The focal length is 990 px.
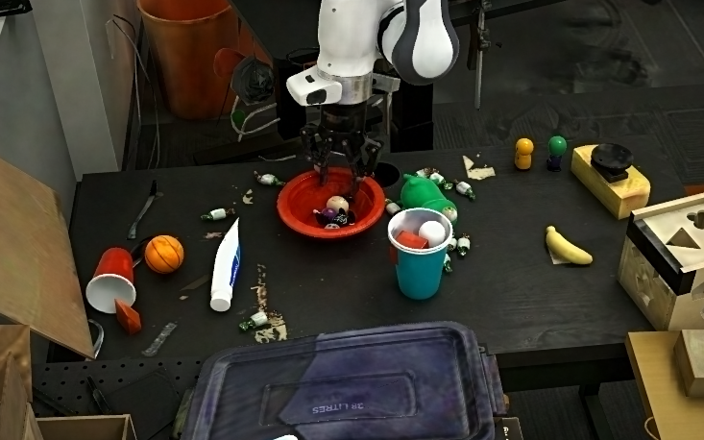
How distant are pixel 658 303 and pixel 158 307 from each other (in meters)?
0.75

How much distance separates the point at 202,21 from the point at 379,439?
2.04 metres

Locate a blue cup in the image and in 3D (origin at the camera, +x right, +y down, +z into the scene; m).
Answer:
(419, 266), at (0.099, 0.069, 1.463)

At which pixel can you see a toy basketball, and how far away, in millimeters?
[157,251], 1544 millimeters

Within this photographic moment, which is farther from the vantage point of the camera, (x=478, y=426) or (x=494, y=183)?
(x=494, y=183)

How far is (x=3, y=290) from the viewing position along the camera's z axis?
135.1cm

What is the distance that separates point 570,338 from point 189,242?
634 millimetres

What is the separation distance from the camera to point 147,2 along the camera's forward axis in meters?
3.10

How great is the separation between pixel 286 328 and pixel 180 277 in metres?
0.21

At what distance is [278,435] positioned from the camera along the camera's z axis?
114.9cm

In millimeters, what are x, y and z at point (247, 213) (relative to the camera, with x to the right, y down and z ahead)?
(-179, -11, 1690)

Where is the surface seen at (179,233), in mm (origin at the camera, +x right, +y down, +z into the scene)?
(-289, 23, 1655)

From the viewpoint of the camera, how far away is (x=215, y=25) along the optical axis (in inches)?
116.91

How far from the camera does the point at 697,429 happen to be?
4.288ft

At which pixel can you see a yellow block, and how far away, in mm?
[602,171], 1670 mm

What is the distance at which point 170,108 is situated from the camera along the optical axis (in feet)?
10.47

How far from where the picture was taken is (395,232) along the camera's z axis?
1.50 m

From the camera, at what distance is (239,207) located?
1.70 m

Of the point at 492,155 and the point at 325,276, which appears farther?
the point at 492,155

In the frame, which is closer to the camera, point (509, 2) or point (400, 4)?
point (400, 4)
